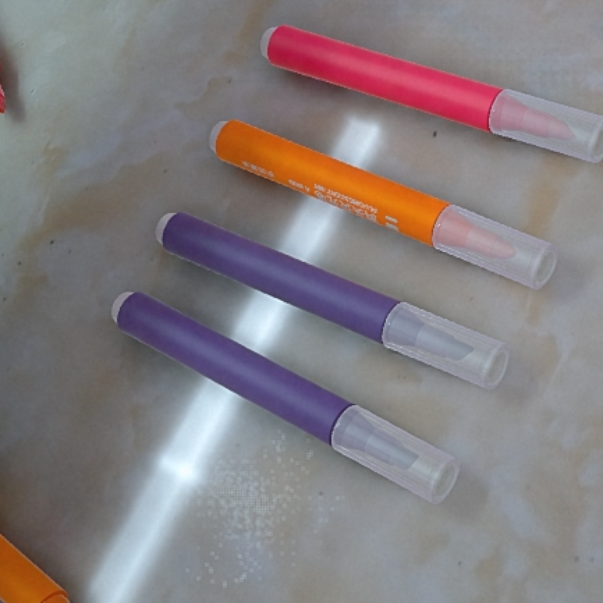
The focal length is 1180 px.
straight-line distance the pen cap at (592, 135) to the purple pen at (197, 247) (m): 0.136
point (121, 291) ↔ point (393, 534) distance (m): 0.139
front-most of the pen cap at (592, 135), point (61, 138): pen cap at (592, 135)
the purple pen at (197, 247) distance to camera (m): 0.404
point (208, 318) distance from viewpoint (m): 0.410
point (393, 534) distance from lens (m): 0.354
